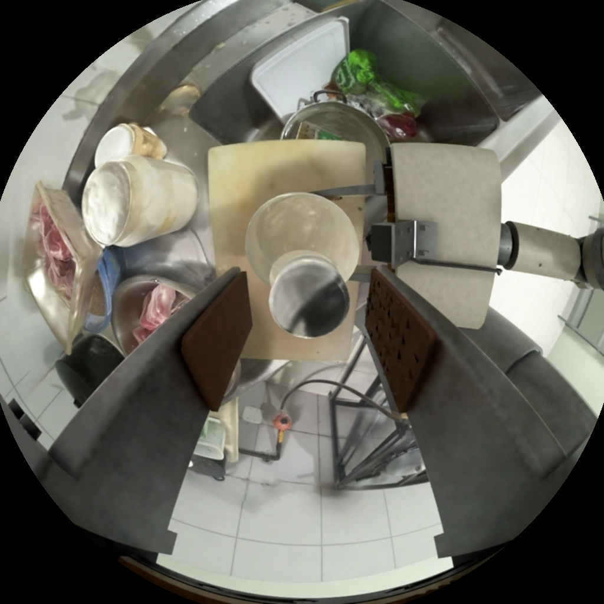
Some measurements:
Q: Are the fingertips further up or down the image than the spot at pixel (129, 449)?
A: The fingertips are further up in the image.
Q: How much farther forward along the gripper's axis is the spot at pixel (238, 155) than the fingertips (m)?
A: 0.236 m.
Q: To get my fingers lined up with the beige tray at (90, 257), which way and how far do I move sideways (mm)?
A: It comes to 286 mm left.
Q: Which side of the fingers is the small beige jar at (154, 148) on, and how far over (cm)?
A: For the small beige jar at (154, 148): 24.0 cm left.
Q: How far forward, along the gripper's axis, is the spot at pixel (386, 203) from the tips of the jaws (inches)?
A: Around 13.6 in forward.
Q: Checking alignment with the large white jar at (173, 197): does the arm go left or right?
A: left
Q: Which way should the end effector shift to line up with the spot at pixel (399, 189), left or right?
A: For the spot at pixel (399, 189), it's right.
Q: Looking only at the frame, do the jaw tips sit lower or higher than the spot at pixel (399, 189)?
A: In the frame, the jaw tips appear lower than the spot at pixel (399, 189).
